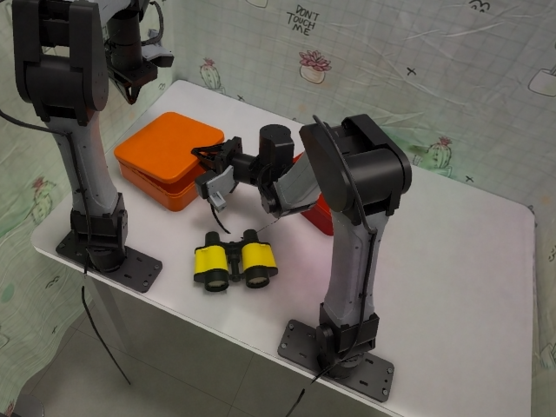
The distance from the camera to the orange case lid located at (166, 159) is 82.2 centimeters.
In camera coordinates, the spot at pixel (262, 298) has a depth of 77.6 centimeters.
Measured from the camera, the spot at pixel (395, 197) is 49.8 centimeters away.
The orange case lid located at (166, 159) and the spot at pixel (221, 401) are 89.8 centimeters apart.
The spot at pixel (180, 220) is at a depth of 85.3 centimeters.
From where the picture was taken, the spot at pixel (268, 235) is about 86.3 centimeters away.
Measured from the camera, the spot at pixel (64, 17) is 47.8 centimeters away.
